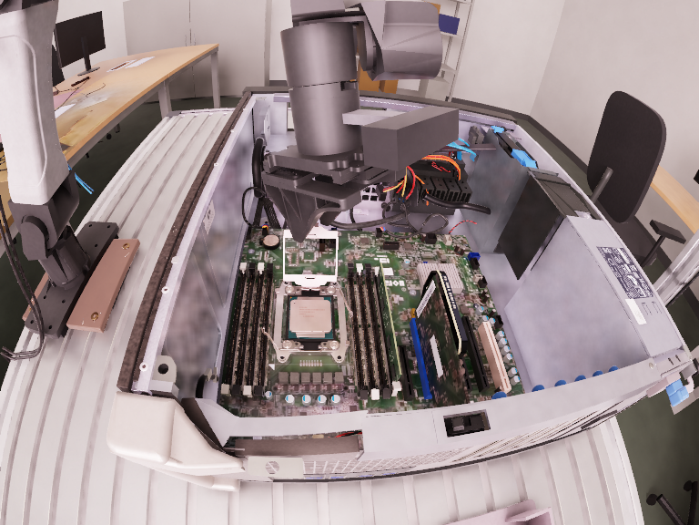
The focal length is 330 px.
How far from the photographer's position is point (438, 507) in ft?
0.784

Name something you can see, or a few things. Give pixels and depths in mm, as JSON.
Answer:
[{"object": "fitted memory module", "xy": [380, 280], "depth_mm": 361}, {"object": "graphics card", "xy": [446, 373], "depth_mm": 262}, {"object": "cpu", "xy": [307, 325], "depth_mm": 329}]

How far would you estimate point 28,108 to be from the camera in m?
0.165

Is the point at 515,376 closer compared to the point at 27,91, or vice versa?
the point at 27,91

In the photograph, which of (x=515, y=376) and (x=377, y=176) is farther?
(x=515, y=376)

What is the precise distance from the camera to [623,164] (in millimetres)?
1061

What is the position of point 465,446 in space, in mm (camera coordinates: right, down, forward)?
(61, 96, 147)

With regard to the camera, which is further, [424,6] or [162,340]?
[424,6]

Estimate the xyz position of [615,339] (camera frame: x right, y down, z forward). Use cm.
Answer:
(22.4, 6.5, 20.8)

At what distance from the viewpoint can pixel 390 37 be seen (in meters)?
0.201

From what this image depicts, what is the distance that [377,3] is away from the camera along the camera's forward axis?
0.180 m

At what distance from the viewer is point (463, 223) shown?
1.656 feet

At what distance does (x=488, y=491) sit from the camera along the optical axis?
255mm

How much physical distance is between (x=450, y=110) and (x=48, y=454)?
0.504 metres

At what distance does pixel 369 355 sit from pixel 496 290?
0.212 meters

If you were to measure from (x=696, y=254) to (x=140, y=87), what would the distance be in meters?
1.950

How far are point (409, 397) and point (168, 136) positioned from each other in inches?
29.07

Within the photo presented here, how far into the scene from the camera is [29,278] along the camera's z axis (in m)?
1.232
